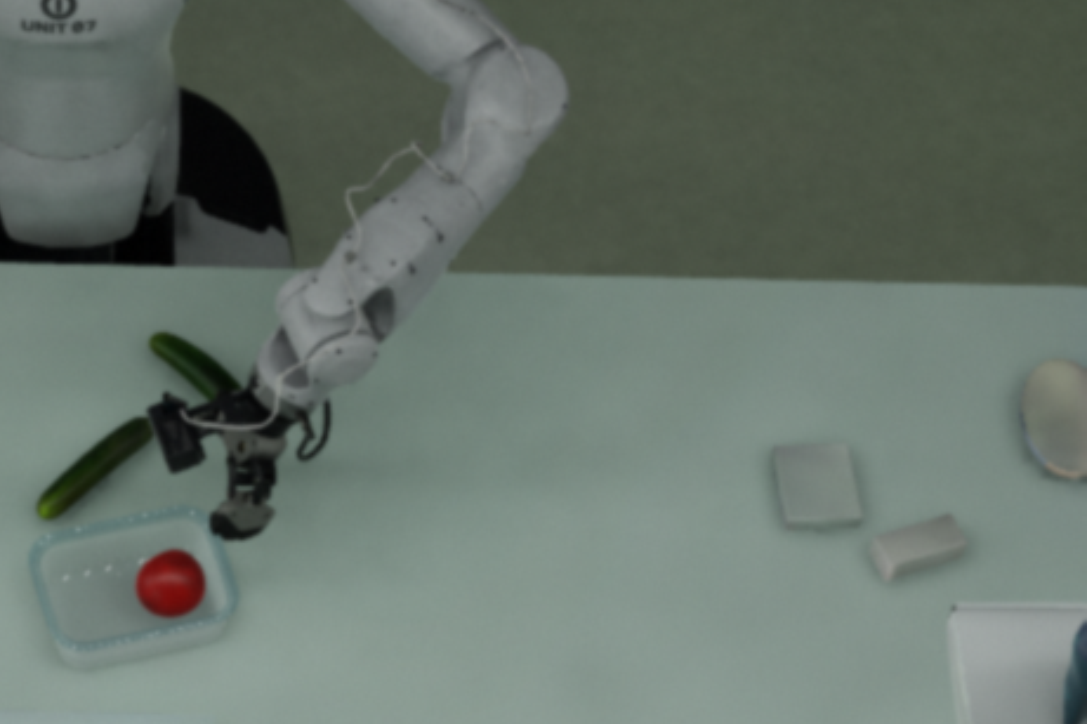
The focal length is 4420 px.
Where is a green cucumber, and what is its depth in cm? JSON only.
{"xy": [74, 484], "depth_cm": 454.0}
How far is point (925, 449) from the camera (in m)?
4.653
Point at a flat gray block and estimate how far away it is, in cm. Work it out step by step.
Location: (807, 498)
Endpoints: (776, 490), (855, 483)
Size in pixels = √((855 − 776)² + (490 − 483)²) = 79 px
Physical size ≈ 8.4 cm
Depth = focal length × physical size ÷ size in pixels = 4420 × 8.4 ÷ 79 = 470.0 cm
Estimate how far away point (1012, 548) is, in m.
4.585
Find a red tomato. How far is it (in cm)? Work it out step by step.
Location: (159, 590)
Endpoints: (146, 609), (195, 560)
Size in pixels = √((195 − 146)² + (609 − 560)²) = 69 px
Physical size ≈ 7.0 cm
Depth = focal length × physical size ÷ size in pixels = 4420 × 7.0 ÷ 69 = 448.4 cm
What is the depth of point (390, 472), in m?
4.605
